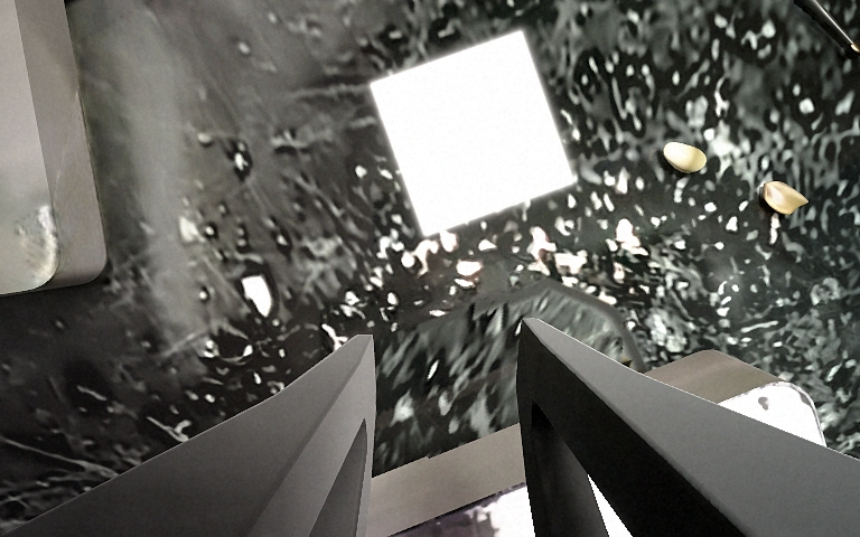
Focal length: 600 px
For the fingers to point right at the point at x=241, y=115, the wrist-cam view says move up.
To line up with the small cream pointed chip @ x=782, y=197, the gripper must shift right.
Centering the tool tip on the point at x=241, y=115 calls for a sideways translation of 2.2 inches to the left.
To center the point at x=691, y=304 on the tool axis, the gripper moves 3.0 inches to the right and 1.2 inches down.
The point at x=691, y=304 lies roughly 4.3 inches from the fingertips.
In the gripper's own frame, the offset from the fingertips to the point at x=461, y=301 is 0.3 inches to the right, 1.1 inches down and 2.7 inches forward.
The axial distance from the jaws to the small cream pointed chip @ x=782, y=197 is 3.2 inches.
